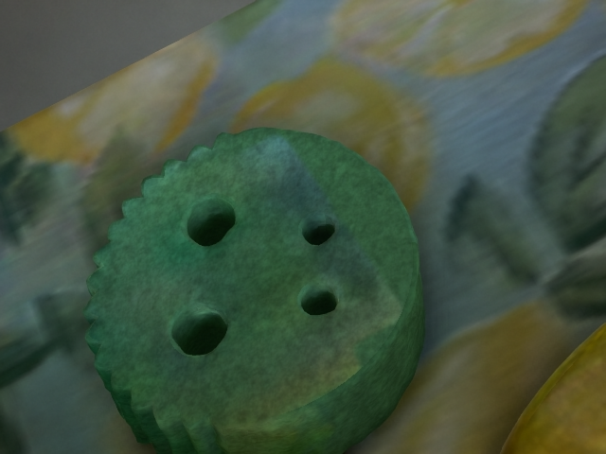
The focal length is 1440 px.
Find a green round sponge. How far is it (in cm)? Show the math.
Location: (208, 305)
Opposite edges: (88, 290), (423, 290)
Span in the image = 423 - 88 = 335 px
Actual span: about 9.5 cm
Depth = focal length * actual span / span in the image = 1440 * 9.5 / 335 = 40.8 cm
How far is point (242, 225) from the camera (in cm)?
40.3
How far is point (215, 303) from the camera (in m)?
0.392
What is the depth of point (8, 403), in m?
0.437
